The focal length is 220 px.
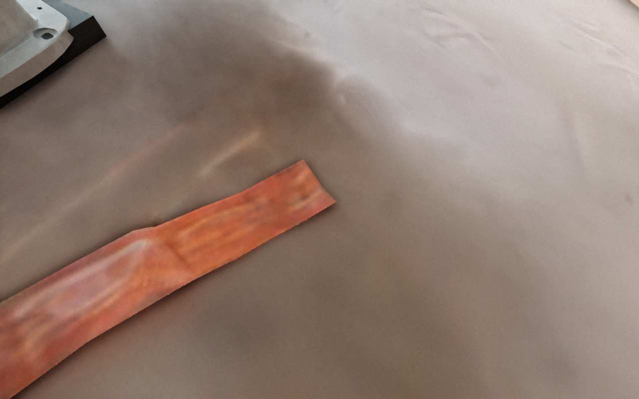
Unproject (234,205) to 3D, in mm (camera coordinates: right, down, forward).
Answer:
(-72, 5, 186)

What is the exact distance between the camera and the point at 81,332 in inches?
4.98

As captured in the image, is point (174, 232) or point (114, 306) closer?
point (114, 306)

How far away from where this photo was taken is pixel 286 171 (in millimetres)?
205

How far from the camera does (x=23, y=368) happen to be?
0.122 m

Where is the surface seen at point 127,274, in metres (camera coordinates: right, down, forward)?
(-0.123, 0.048, 0.140)

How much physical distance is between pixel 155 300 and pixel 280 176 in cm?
12.5

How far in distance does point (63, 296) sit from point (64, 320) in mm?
15

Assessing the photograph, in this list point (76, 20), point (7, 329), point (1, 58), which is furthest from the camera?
point (76, 20)

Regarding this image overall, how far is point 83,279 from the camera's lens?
14.1cm

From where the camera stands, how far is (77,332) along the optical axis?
4.98 inches

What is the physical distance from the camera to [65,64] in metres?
0.209

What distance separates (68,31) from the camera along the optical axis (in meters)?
0.202

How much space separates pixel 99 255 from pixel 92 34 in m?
0.229

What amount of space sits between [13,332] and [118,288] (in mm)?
55

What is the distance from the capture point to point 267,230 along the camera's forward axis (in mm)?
184

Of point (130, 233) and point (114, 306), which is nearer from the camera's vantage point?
point (114, 306)
